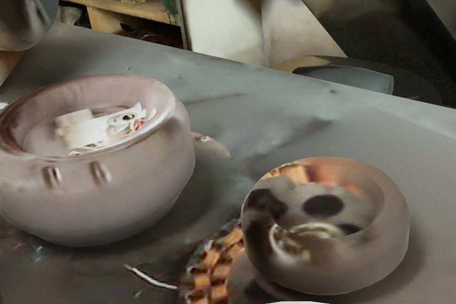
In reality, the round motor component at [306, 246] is 4.3 in wide.
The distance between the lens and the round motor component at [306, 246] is 15.5 in.
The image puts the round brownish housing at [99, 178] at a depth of 16.9 in.
